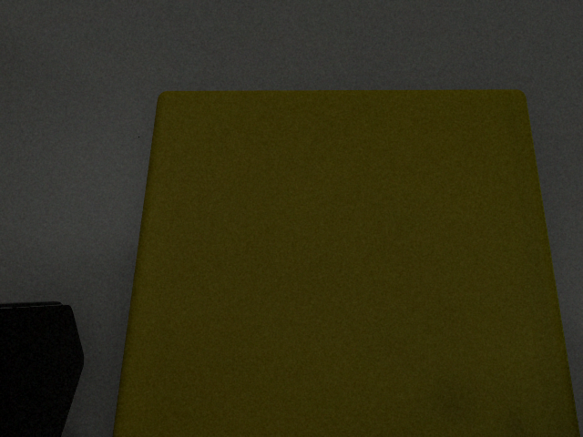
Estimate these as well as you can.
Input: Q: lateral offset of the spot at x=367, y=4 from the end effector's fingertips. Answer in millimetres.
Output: Looks like 12 mm to the right.
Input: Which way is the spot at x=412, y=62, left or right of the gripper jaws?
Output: Confirmed: right.
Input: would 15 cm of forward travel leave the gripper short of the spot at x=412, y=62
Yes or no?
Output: no
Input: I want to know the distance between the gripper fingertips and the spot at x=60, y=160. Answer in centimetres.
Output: roughly 7.7 cm
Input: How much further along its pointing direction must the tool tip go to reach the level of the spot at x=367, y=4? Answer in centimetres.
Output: The spot at x=367, y=4: 9.1 cm.
